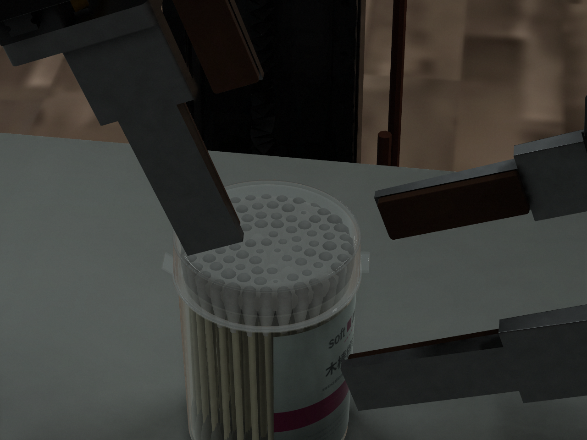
depth at the spot at <130, 365>: 57.6cm
the spot at <468, 218> z distance from camera: 53.7cm
the spot at <235, 166> distance from lens: 67.4cm
the spot at <102, 60> z distance from camera: 42.0cm
the spot at <386, 411> depth value: 55.8cm
the spot at <301, 109> distance from viewpoint: 124.6cm
distance camera to the spot at <571, 416>: 55.6cm
